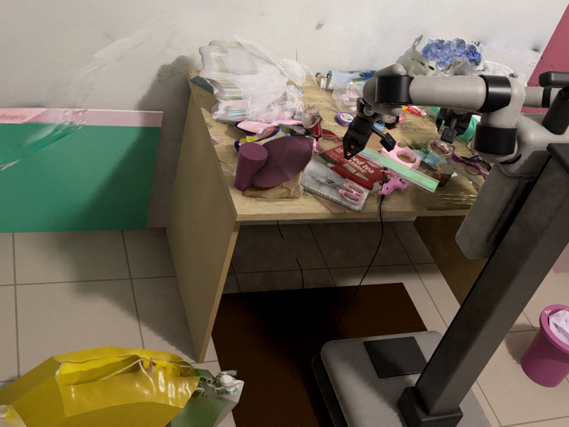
From the viewpoint of this photo, the pink glue gun at pixel (388, 185) is 2.2 metres away.
Of the point at (24, 371) and the plum-purple bouquet at pixel (280, 164), nearest the camera position is the plum-purple bouquet at pixel (280, 164).
The distance from the camera to the point at (141, 306) is 2.6 metres.
Looking through the camera, the point at (78, 346) is about 2.4 metres away.
The estimated depth of the point at (153, 288) from the camera is 2.7 metres.
The distance between the camera and the blue rose bouquet at pixel (444, 54) comes out to 2.6 metres.
The estimated depth of the point at (69, 306) from the camera is 2.5 metres.
